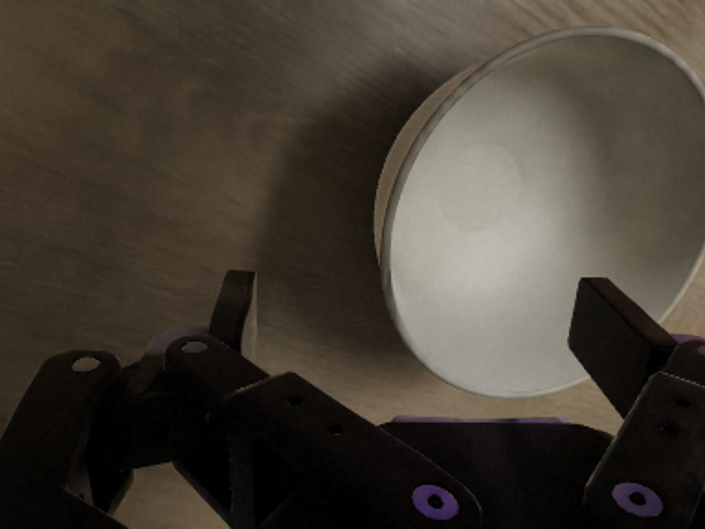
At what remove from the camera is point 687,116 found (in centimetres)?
24.3

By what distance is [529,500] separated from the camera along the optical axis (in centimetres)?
8.4

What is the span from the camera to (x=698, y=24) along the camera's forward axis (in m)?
0.305

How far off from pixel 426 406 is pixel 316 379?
7.1 cm

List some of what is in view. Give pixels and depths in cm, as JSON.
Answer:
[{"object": "white bowl", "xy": [628, 184], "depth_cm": 28.5}]

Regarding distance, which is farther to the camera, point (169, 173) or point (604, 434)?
point (169, 173)

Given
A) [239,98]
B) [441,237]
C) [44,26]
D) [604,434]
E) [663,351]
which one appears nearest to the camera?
[604,434]

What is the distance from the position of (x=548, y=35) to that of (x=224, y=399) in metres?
0.168

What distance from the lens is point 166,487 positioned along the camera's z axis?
12.25 inches

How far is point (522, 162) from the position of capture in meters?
0.296

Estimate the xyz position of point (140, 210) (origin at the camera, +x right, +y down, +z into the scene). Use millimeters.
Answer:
(-90, -23, 255)

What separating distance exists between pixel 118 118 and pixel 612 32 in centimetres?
18.6

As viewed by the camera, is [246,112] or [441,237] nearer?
[246,112]

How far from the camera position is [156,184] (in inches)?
9.99

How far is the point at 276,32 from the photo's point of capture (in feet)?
0.807

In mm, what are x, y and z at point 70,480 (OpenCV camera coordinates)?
(-39, 30, 83)

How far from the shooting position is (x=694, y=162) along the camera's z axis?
25.4 centimetres

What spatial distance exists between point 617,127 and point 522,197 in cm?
5.3
